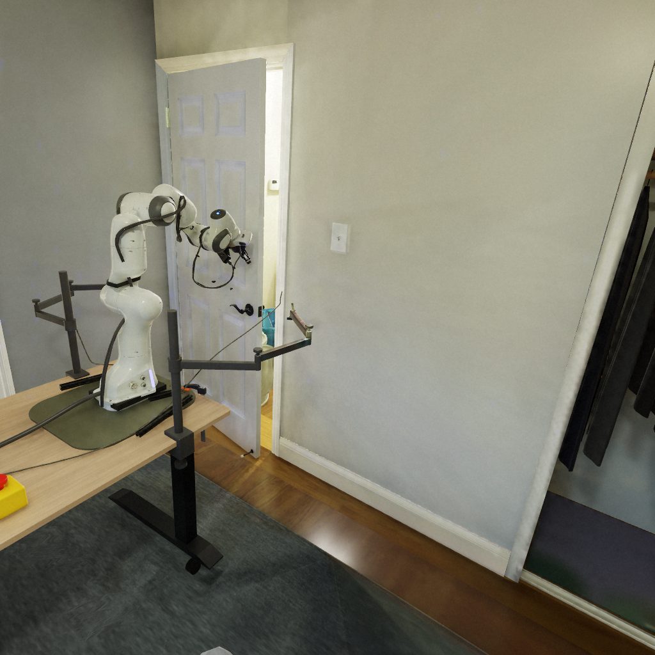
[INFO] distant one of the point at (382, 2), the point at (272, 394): the point at (272, 394)
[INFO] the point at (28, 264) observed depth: 2.0 m
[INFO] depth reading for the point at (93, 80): 2.1 m
